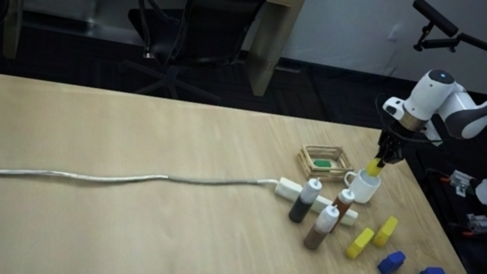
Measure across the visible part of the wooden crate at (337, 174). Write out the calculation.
True size ≈ 17.9 cm
Edge pixels: (298, 161), (351, 164)
Size in the image = √((351 - 298)² + (164 - 161)²) = 53 px
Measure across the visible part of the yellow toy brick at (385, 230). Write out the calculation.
True size ≈ 10.9 cm
Edge pixels: (376, 245), (394, 217)
Size in the image = √((394 - 376)² + (245 - 217)²) = 33 px
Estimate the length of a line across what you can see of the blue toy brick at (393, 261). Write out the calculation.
True size ≈ 8.5 cm
Edge pixels: (381, 272), (403, 253)
Size in the image = √((403 - 381)² + (272 - 253)²) = 29 px
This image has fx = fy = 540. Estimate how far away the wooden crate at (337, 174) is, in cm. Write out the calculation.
Depth = focal length × true size / size in the image = 540 × 17.9 / 53 = 182.4 cm
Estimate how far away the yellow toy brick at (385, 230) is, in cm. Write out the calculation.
Depth = focal length × true size / size in the image = 540 × 10.9 / 33 = 178.4 cm
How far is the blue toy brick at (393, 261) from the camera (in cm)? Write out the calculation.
Depth = focal length × true size / size in the image = 540 × 8.5 / 29 = 158.3 cm
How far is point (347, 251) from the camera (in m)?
1.569
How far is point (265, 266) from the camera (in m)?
1.450
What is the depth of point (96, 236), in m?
1.346
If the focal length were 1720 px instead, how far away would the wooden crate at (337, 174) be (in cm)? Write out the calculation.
Depth = focal length × true size / size in the image = 1720 × 17.9 / 53 = 580.9 cm
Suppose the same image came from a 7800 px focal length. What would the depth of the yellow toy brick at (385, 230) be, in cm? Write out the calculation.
Depth = focal length × true size / size in the image = 7800 × 10.9 / 33 = 2576.4 cm
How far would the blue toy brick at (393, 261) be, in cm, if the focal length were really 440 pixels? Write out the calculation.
Depth = focal length × true size / size in the image = 440 × 8.5 / 29 = 129.0 cm
